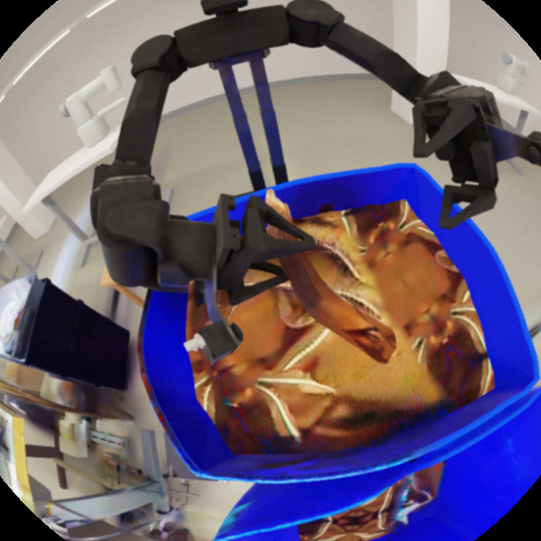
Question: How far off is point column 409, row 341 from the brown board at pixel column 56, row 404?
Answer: Best guess: 120.2 centimeters.

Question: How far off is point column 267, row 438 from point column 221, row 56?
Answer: Best guess: 80.5 centimeters.

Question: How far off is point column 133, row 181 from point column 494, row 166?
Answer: Best guess: 38.4 centimeters.

